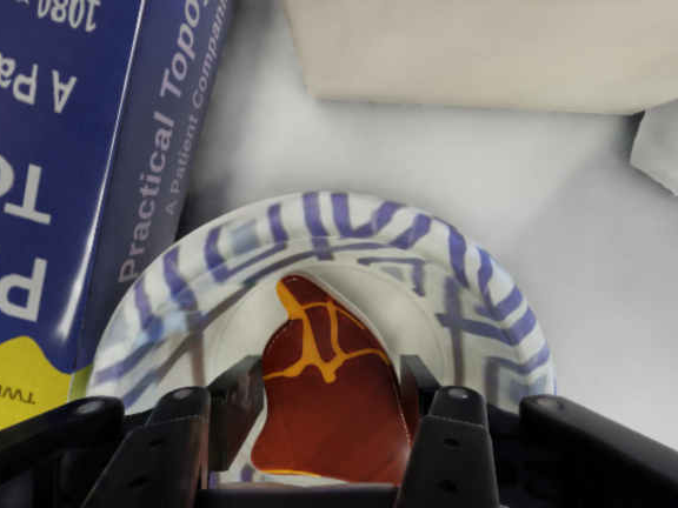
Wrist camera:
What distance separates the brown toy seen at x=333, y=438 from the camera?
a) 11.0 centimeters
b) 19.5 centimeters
a)
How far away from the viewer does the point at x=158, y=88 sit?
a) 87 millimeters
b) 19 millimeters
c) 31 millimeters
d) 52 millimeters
a)
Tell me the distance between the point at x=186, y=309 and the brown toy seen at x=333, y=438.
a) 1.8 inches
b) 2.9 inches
b)
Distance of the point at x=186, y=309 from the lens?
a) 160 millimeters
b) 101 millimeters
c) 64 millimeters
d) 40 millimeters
b)
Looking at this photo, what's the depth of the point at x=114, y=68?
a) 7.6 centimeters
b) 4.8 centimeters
a)
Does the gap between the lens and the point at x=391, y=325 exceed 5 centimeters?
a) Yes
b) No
a)
